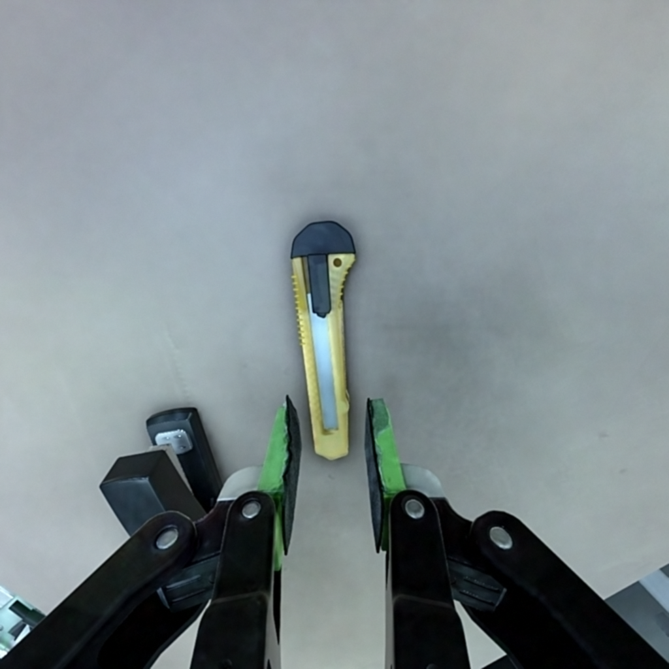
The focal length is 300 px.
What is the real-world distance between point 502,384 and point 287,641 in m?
0.276

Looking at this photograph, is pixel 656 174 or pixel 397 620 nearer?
pixel 397 620

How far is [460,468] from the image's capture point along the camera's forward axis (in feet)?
0.683

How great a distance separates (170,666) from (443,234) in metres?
0.411

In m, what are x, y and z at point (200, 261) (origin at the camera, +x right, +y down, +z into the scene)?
(-0.079, -0.043, 0.174)

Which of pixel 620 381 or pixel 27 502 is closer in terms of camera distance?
pixel 620 381

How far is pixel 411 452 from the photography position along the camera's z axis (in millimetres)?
205

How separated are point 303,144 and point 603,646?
0.201 metres

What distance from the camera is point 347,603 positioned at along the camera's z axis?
0.238 m

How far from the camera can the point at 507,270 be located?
0.176 m

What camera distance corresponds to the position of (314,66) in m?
0.151

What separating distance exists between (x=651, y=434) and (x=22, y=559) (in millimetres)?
469

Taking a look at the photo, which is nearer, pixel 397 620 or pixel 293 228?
pixel 397 620

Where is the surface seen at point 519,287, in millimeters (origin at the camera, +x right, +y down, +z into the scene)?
(111, -29, 178)

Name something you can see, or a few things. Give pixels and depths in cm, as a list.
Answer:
- yellow box cutter (325, 364): 18.0 cm

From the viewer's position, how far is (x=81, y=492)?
213 mm

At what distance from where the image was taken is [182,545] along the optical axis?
6.8 cm

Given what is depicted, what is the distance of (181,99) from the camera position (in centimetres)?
15.5
